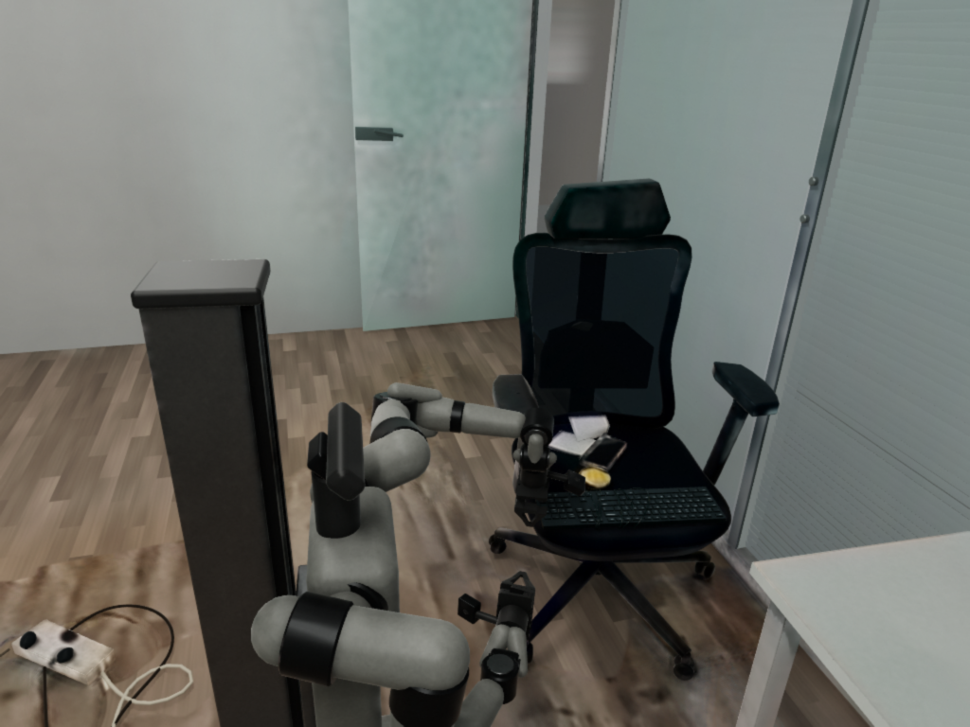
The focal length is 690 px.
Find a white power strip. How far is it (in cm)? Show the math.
Position in the image: (78, 661)
Endpoints: (23, 633), (105, 669)
Size in the image = √((105 - 23)² + (669 - 633)²) = 90 px
Actual size ≈ 23.6 cm
Distance = focal length × actual size / size in the image = 690 × 23.6 / 90 = 180.9 cm
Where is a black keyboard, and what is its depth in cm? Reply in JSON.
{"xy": [673, 505], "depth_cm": 166.6}
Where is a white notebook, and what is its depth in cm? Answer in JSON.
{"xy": [584, 434], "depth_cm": 195.3}
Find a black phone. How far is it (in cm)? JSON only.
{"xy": [609, 453], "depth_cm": 186.5}
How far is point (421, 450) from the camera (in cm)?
106.8
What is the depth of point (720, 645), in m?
1.884
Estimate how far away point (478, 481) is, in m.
2.540
